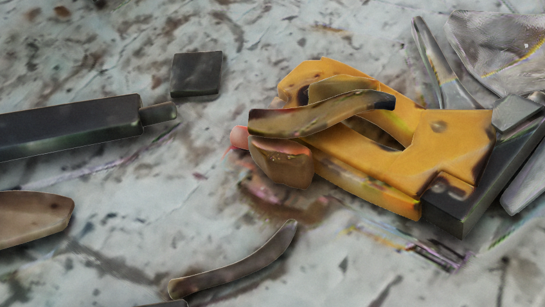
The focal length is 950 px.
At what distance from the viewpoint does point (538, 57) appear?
0.689 meters

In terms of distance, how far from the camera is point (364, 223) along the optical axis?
62.6 centimetres

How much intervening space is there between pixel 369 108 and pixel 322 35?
0.125 metres

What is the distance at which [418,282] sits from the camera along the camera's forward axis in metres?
0.595

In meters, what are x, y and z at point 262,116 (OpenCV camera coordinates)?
(-0.007, -0.025, 0.643)

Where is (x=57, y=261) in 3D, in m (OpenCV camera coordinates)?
(-0.142, 0.071, 0.634)

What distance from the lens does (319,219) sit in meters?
0.632

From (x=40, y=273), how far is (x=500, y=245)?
0.984 feet

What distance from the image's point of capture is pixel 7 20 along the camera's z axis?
78.1cm

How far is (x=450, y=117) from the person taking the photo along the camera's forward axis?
638 mm

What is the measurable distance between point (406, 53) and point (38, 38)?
0.291 metres

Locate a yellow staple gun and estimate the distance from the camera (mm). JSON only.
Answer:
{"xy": [478, 165], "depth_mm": 611}

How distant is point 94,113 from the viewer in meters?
0.677

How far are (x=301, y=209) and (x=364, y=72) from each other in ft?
0.424

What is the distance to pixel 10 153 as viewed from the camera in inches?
26.16

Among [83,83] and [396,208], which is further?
[83,83]

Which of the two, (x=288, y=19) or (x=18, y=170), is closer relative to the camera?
(x=18, y=170)

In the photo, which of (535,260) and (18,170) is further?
(18,170)
